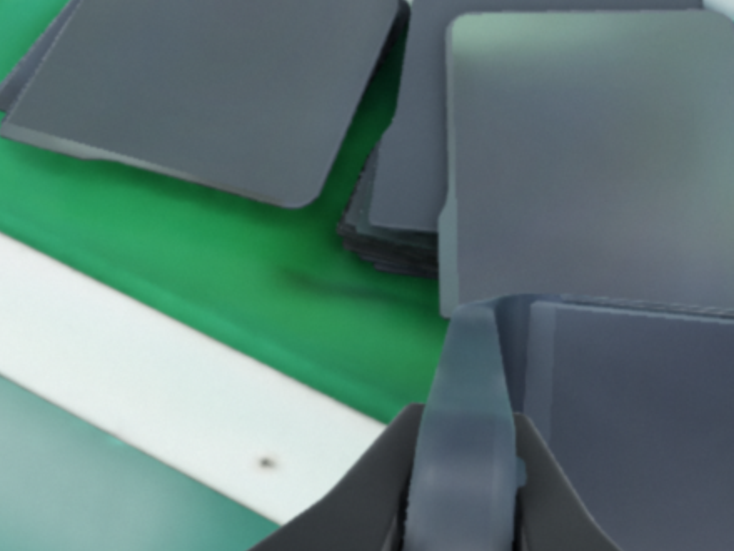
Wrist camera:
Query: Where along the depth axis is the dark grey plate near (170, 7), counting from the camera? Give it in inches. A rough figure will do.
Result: The camera is 16 inches from the dark grey plate near (170, 7).
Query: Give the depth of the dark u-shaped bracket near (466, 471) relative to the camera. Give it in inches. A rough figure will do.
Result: It's about 3 inches away.
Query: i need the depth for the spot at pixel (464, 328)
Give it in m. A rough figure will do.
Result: Its depth is about 0.17 metres.
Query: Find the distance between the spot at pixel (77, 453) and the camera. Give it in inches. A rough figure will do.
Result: I'd say 14 inches.
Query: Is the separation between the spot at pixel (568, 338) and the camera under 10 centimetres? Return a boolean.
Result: False
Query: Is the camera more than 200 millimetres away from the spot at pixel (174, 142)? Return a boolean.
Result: True
